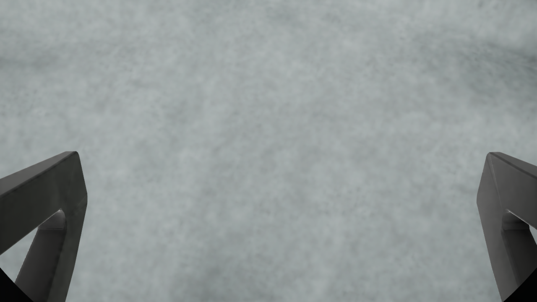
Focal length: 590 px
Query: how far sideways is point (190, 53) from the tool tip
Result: 2.9 cm left.
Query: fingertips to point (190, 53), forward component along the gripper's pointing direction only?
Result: ~7.0 cm.
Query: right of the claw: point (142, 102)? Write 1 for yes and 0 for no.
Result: 0
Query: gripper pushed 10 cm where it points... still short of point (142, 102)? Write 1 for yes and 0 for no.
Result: 0
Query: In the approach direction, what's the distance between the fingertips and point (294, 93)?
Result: ~6.1 cm.
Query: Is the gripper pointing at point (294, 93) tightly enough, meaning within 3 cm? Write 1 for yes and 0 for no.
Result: 1
